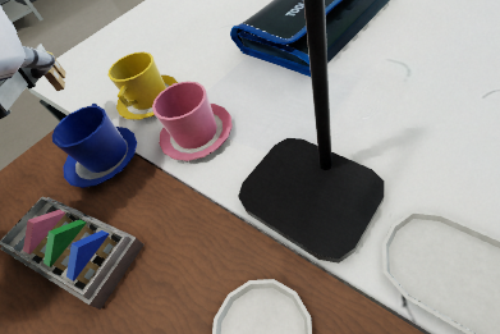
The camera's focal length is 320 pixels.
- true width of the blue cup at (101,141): 80 millimetres
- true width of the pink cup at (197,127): 58 millimetres
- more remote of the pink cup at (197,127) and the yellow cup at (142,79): The yellow cup
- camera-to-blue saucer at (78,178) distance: 382 millimetres
